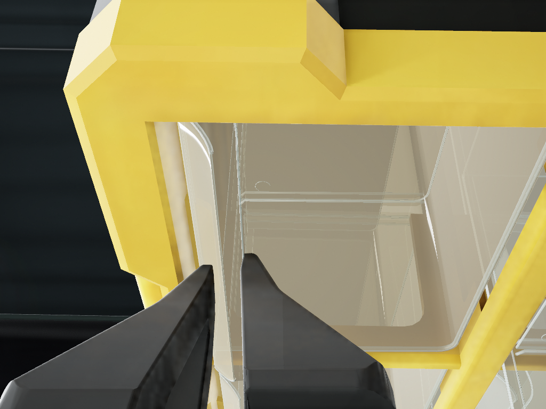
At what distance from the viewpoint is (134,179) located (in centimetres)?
13.2

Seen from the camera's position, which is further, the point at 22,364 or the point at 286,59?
the point at 22,364

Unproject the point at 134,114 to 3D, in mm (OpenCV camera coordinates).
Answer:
(-25, -16, 118)

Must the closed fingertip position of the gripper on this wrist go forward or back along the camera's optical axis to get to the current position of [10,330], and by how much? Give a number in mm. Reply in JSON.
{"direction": "forward", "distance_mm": 1533}

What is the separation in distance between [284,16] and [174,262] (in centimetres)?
6.8

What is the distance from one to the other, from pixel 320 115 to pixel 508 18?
43mm

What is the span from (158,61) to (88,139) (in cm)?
2.4

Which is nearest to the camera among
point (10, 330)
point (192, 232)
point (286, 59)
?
point (286, 59)

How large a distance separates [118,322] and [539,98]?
1.617m

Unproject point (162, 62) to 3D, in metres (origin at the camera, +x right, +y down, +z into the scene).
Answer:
(-0.018, -0.024, 0.108)

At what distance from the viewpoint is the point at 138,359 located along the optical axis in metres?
0.098

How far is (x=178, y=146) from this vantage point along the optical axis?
0.144 meters

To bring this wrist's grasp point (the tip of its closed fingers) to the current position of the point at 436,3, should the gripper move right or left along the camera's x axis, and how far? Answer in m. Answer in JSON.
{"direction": "right", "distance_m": 0.043}

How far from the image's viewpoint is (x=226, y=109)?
11.7 centimetres

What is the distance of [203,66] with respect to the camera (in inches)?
4.29

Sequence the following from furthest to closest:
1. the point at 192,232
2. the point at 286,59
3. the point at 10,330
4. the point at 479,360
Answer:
the point at 10,330 > the point at 479,360 > the point at 192,232 > the point at 286,59

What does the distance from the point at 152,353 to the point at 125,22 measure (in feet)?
0.181

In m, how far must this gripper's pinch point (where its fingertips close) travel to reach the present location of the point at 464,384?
0.102

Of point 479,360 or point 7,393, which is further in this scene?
point 479,360

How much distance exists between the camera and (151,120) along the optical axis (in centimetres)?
11.9

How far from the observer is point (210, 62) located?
10.8 centimetres

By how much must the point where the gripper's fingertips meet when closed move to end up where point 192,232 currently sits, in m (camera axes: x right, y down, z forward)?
(-0.010, -0.012, 0.001)

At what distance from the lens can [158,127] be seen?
0.408 feet

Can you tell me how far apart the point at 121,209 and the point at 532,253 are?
0.099 metres

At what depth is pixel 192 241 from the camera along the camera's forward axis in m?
0.168

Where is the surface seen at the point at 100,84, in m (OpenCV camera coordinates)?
(-0.030, -0.021, 0.113)

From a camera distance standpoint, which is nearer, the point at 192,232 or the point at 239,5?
the point at 239,5
